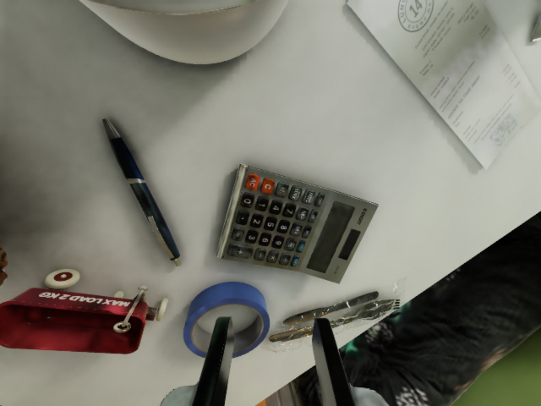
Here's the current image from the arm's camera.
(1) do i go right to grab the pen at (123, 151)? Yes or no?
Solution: No
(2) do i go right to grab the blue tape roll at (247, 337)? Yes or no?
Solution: No
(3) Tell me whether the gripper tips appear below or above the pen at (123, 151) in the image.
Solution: Below
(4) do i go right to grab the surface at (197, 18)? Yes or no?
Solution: No
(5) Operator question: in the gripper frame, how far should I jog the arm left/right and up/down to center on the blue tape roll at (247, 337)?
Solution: 3.0 cm left, 15.2 cm down
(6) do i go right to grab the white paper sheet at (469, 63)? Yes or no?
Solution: Yes
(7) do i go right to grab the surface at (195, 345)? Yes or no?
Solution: No
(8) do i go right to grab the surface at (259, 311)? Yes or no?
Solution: No
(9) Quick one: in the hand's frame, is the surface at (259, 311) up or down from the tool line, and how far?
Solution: 9.9 cm down
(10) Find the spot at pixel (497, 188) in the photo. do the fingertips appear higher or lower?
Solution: Lower
